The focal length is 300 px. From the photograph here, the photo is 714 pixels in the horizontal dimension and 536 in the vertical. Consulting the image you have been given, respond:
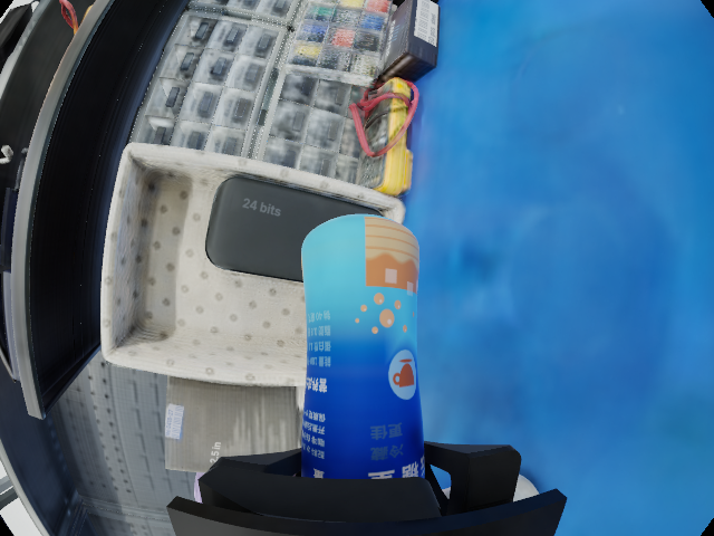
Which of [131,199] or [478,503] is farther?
[131,199]

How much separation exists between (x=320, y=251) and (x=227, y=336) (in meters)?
0.306

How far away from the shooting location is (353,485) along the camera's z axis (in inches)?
2.82

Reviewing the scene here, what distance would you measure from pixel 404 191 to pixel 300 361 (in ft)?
0.843

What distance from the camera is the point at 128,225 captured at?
0.878 ft

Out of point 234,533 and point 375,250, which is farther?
point 375,250

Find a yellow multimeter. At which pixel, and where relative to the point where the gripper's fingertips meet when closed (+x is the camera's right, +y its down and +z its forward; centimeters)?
[388,140], offset (3.7, -26.5, 20.9)

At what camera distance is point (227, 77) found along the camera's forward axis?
34.2 cm

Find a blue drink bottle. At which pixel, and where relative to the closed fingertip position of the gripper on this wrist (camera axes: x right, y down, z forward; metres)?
(339, 440), offset (-0.010, -0.035, -0.038)

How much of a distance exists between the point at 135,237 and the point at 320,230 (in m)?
0.303

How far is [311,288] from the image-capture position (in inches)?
5.30

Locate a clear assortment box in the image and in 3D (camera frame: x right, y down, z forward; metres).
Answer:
(358, 27), at (0.003, -0.362, 0.351)

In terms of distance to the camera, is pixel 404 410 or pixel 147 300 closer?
pixel 404 410

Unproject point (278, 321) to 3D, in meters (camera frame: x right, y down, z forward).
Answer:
(-0.108, 0.073, 0.400)

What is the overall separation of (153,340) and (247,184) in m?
0.229

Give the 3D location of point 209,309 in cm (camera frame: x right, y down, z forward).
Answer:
(-19.4, 5.5, 35.9)

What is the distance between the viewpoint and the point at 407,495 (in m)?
0.065

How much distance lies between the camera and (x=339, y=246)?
128 mm

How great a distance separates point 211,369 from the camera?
0.977ft

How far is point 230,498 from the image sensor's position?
2.42 inches
